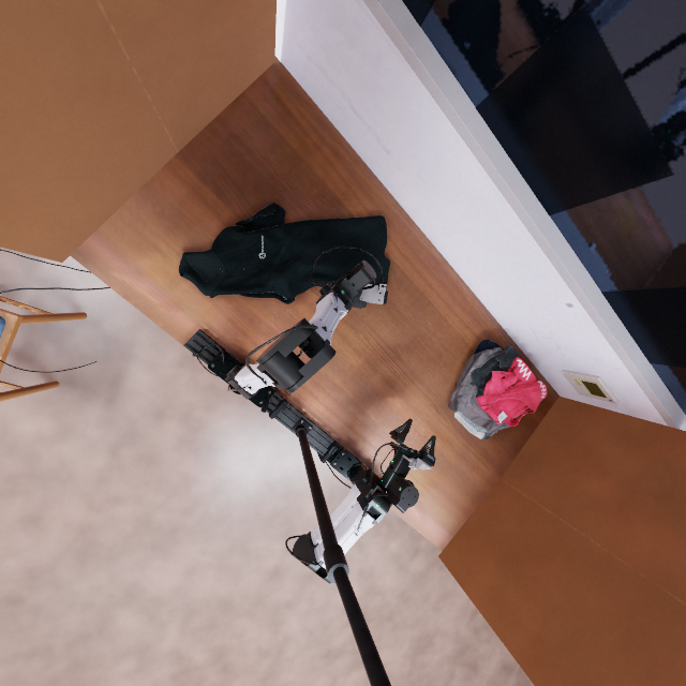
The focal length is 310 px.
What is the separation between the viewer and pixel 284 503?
180.7 centimetres

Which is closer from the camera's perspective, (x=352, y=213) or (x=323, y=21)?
(x=323, y=21)

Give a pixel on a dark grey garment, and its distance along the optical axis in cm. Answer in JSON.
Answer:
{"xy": [477, 373], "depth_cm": 111.8}

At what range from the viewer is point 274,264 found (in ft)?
3.082

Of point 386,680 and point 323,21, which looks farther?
point 323,21

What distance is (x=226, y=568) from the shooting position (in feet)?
5.749

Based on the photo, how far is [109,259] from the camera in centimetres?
84.3

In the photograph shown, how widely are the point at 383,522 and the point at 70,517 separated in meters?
1.687

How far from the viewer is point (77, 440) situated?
4.916 feet

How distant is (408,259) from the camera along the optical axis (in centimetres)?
107.7

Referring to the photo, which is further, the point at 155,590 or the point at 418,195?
the point at 155,590

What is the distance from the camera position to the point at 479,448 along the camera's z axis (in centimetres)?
123.5

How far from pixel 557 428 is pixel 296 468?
1319mm

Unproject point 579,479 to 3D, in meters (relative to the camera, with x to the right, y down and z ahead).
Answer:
(0.803, 0.465, 1.058)

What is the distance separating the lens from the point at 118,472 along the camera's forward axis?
1559 millimetres

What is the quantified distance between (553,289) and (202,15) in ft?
3.317

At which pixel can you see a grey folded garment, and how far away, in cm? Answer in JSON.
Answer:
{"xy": [473, 424], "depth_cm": 116.3}

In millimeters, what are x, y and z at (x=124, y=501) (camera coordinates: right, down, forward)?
(-1107, 802, 1579)

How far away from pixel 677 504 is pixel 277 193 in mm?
1422

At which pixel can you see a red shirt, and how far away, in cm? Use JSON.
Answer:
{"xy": [520, 379], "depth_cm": 111.5}
